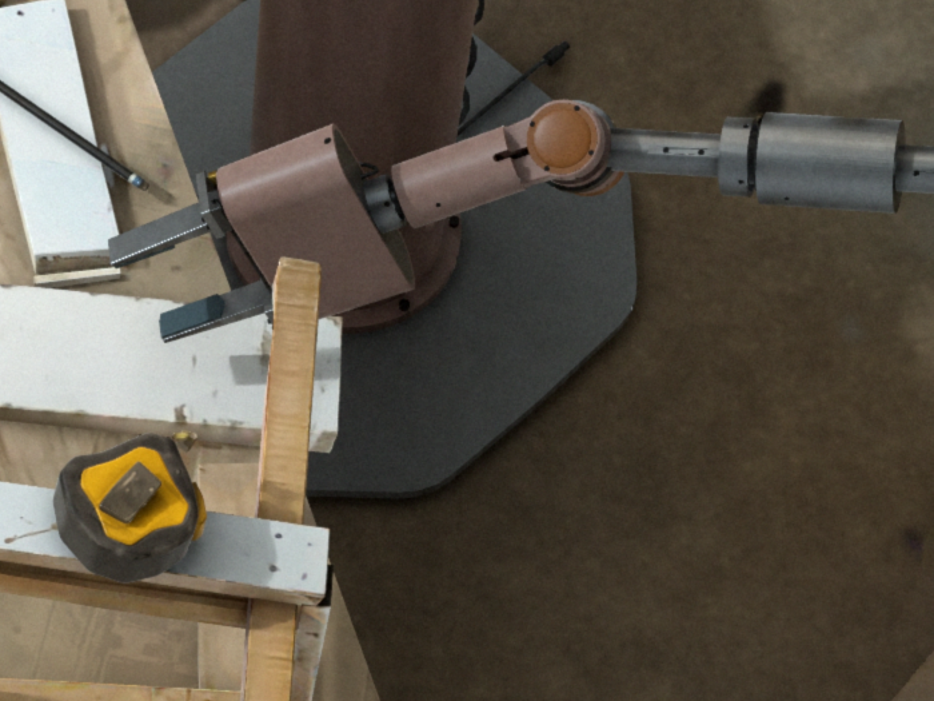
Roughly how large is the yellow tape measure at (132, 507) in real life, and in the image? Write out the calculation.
Real size ≈ 8.7 cm
Endpoints: (56, 517), (203, 499)
Size in pixels = √((203 - 56)² + (517 - 499)²) = 148 px
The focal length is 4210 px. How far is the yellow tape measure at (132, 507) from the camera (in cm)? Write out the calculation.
Depth = focal length · real size / size in pixels = 4210 · 8.7 / 148 = 247.5 cm
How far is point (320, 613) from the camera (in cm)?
250.7
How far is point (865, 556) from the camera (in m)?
3.644
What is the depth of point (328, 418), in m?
2.841
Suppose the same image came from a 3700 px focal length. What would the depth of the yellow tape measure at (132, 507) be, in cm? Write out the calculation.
Depth = focal length · real size / size in pixels = 3700 · 8.7 / 148 = 217.5 cm
